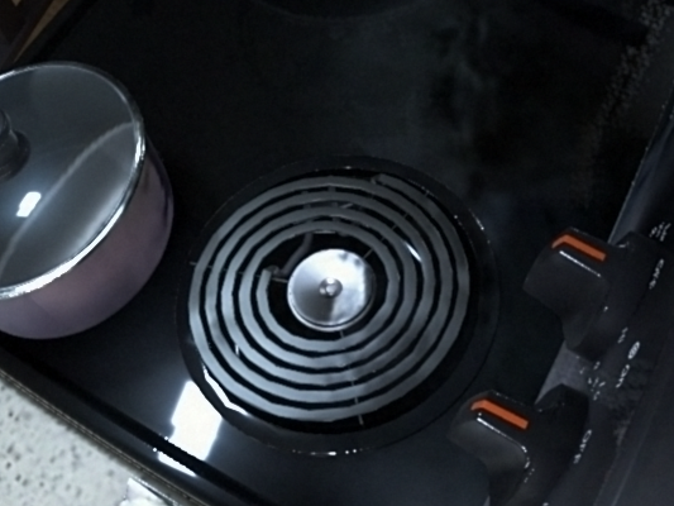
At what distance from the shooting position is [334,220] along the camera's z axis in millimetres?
608

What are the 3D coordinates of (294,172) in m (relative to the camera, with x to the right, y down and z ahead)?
(-0.032, -0.060, 0.624)

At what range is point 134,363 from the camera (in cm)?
57.7

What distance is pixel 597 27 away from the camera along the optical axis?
65.3cm

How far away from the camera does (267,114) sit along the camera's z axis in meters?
0.661

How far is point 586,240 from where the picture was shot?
29.1cm

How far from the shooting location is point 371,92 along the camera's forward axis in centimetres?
65.5

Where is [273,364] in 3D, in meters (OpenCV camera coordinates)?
(-0.042, 0.074, 0.546)

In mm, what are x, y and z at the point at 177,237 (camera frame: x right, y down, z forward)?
(-120, -11, 620)

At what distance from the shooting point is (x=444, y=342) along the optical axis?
535 mm

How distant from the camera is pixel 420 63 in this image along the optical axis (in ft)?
2.170

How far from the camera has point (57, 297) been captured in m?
0.523
